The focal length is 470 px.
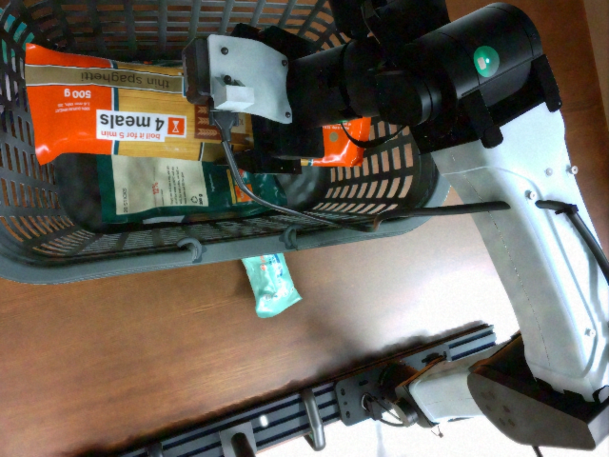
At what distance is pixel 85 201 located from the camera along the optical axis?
602 millimetres

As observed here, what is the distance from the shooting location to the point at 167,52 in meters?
0.62

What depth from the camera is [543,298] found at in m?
0.29

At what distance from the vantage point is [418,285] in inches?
30.68

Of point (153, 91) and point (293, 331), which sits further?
point (293, 331)

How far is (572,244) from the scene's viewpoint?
0.28 metres

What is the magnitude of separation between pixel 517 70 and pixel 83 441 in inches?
25.78

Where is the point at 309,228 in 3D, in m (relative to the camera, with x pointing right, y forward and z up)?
(0.005, 0.451, 0.000)

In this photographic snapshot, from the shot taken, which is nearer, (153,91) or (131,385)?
(153,91)

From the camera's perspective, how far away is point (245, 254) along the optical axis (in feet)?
1.37

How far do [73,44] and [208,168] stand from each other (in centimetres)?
21.4

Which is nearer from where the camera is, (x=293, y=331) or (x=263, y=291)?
(x=263, y=291)

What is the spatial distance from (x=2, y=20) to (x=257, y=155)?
0.28m

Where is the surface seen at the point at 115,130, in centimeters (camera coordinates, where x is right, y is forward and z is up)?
(-16.0, 40.1, 8.2)

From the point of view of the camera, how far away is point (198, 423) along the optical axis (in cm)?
66.4

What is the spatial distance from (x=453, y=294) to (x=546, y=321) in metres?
0.51

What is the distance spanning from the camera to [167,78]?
0.42m
